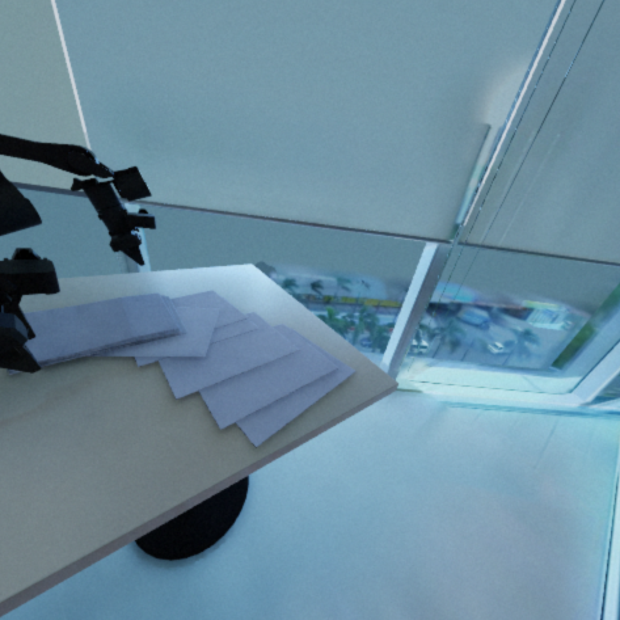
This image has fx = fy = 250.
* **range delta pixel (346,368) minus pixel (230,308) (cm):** -14.8
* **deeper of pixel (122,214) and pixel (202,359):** pixel (122,214)
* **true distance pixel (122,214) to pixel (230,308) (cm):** 34.3
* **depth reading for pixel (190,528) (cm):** 81.2
